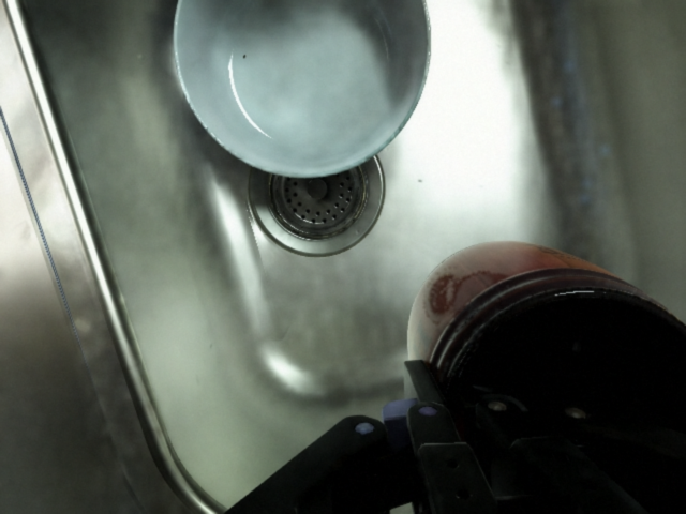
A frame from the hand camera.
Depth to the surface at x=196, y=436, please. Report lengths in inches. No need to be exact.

around 11 in

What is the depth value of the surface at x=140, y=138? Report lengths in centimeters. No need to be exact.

around 31 cm

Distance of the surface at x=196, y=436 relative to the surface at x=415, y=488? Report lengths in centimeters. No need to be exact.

around 21 cm

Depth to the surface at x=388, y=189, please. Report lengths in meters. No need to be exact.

around 0.38 m

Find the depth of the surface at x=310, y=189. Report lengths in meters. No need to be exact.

around 0.39 m

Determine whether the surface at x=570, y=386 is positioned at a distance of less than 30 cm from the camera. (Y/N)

Y

